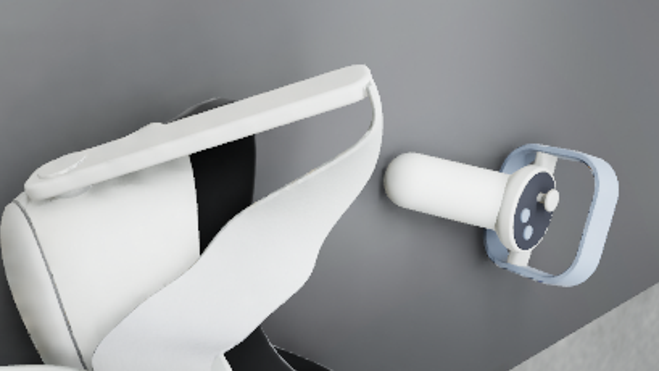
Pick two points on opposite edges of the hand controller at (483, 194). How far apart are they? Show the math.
Actual span ≈ 13.9 cm
Edges: (388, 166), (607, 231)
Span in the image = √((607 - 388)² + (231 - 166)²) = 228 px
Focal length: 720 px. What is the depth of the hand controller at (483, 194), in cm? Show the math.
Distance from the camera = focal length · actual span / span in the image = 720 · 13.9 / 228 = 43.9 cm
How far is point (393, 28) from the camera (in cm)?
41.3
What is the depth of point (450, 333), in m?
0.50
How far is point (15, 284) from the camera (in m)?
0.28
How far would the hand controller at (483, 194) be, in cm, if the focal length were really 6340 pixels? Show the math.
Distance from the camera = focal length · actual span / span in the image = 6340 · 13.9 / 228 = 386.5 cm
